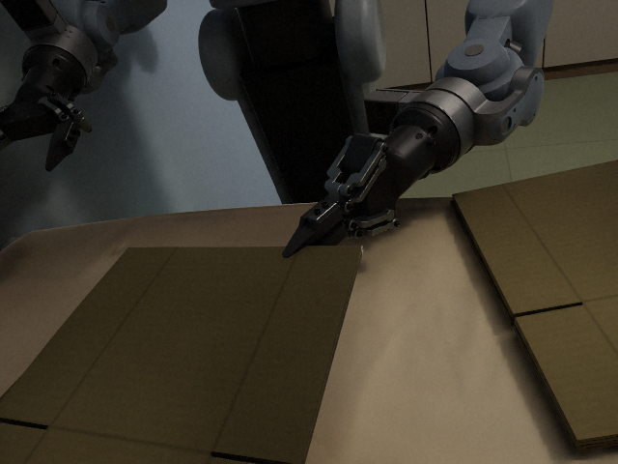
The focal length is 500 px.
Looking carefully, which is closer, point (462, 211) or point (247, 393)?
point (247, 393)

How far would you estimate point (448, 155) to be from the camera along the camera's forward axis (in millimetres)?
458

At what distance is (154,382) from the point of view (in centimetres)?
31.1

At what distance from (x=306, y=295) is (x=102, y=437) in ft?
0.488

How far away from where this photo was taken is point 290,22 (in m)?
0.699

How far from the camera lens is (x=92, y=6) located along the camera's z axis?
65.2 centimetres

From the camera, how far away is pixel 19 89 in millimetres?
564

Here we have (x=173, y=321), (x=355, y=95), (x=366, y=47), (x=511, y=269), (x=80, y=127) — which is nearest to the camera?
(x=173, y=321)

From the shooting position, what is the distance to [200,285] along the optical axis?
14.81 inches

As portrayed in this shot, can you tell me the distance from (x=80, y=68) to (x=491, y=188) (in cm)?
49.9

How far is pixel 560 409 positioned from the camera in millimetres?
312

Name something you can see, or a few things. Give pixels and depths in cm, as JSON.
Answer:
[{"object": "flat cardboard blank", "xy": [611, 443], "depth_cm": 29.8}]

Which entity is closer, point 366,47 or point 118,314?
point 118,314

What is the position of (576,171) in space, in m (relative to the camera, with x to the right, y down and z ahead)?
(0.264, -0.060, 0.494)

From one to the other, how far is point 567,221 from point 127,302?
1.231ft

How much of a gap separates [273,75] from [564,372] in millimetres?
579

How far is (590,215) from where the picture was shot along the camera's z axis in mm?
441

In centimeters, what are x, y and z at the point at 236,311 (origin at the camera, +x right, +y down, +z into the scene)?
(-5.0, 5.5, 34.5)
